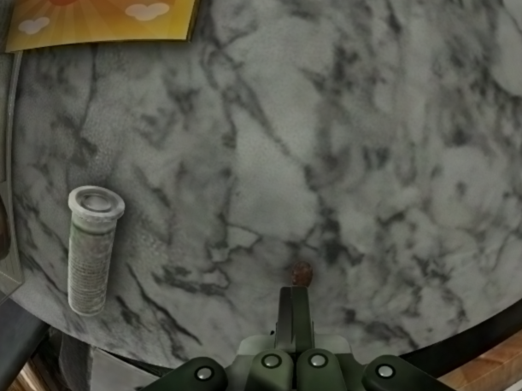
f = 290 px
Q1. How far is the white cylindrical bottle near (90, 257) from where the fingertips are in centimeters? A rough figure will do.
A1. 12 centimeters

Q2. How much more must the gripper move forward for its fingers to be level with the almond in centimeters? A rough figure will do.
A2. 4 centimeters

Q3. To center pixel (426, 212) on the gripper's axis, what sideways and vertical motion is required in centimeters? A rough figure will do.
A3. Right by 8 centimeters; up by 2 centimeters

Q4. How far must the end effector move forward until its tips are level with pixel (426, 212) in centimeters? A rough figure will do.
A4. 5 centimeters

